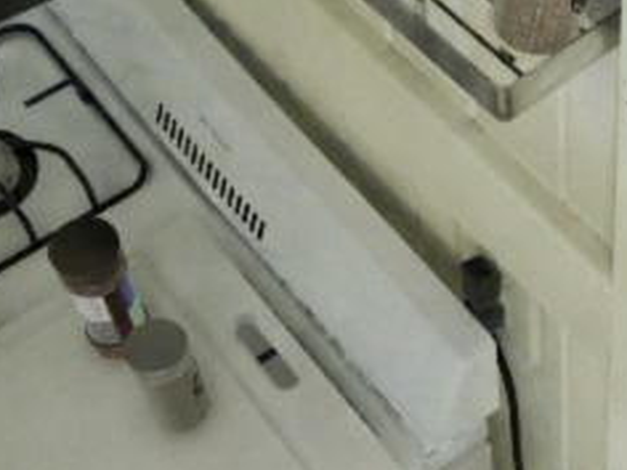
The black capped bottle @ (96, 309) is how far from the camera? About 1.17 m
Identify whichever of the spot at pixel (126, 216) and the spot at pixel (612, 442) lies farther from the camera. The spot at pixel (126, 216)
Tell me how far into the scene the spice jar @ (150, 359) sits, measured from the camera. About 1.11 m
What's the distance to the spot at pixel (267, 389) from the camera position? About 1.19 m
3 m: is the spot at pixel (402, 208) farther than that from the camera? Nope
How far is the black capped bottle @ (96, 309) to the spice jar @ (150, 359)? About 0.08 m
